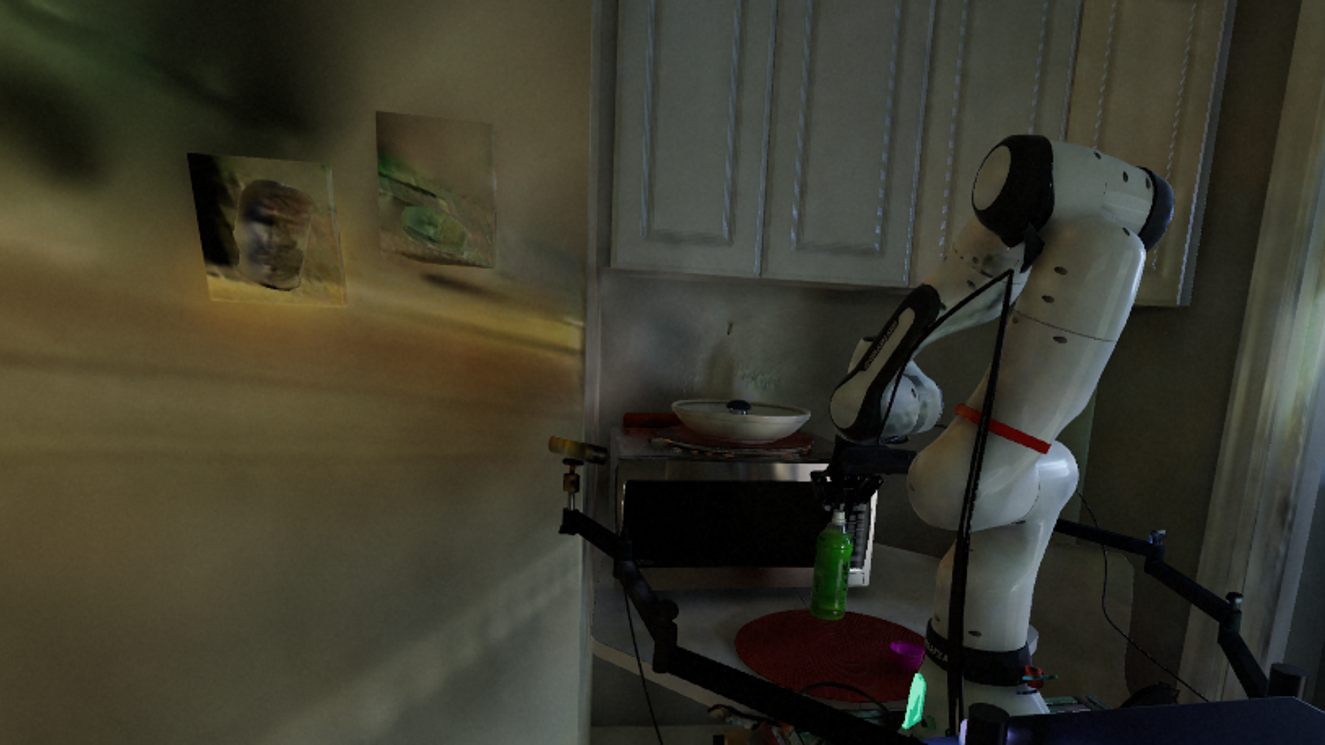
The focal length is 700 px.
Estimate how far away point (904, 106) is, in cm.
153.9
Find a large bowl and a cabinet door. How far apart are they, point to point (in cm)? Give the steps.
Large bowl: pixel (726, 428), depth ≈ 154.7 cm
Cabinet door: pixel (677, 17), depth ≈ 145.4 cm
Offset in the image plane ≈ 85.3 cm
Depth offset = 154.7 − 145.4 = 9.3 cm
Distance = √(offset in the image plane² + depth offset²) = √(85.3² + 9.3²) = 85.8 cm
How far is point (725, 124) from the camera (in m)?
1.50
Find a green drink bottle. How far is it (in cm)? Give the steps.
Location: (837, 544)
Edge pixels: (826, 619), (838, 509)
Size in pixels = √((838 − 826)² + (619 − 509)²) = 111 px
Real size ≈ 20.6 cm
Distance = focal length × real size ÷ size in pixels = 700 × 20.6 ÷ 111 = 129.9 cm
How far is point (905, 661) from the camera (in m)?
1.19
